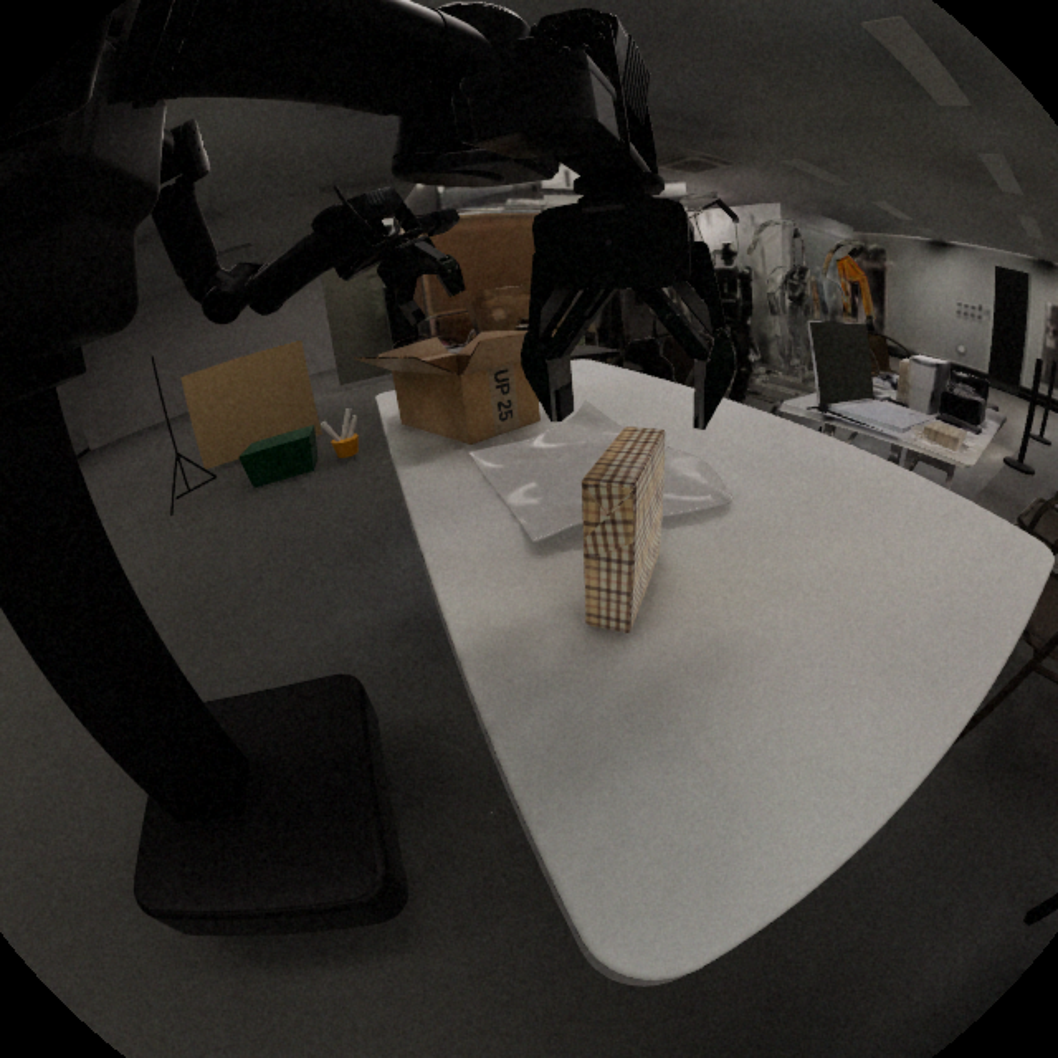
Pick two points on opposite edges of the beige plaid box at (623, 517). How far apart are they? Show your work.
True span ≈ 13.2 cm
Edges: (623, 429), (623, 631)
Apparent span = 631 − 429 = 202 px
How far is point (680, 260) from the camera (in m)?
0.186
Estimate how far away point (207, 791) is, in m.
0.583
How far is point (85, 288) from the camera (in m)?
0.263
